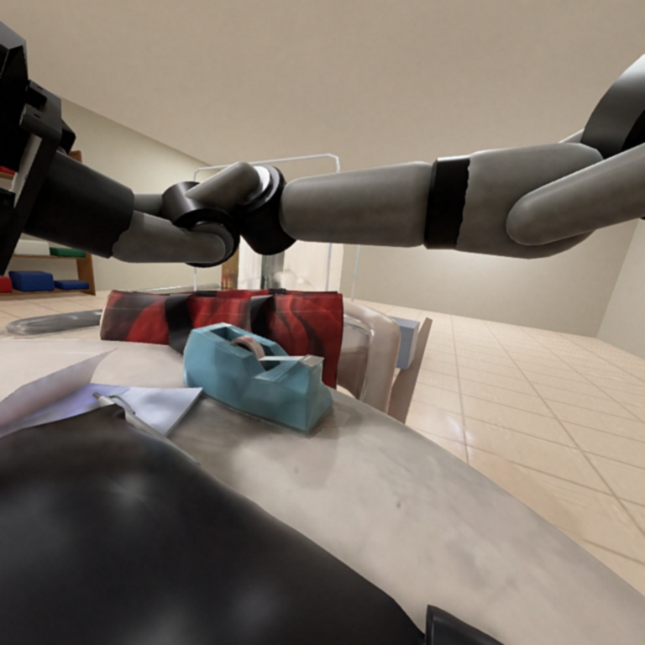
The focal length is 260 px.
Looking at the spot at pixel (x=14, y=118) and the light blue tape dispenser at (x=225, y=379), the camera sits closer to the spot at pixel (x=14, y=118).
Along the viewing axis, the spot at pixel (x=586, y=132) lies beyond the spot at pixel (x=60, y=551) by 3.6 inches.
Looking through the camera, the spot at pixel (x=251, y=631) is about 2.9 inches away.
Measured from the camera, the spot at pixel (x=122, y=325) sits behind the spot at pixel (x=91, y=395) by 6.7 inches.
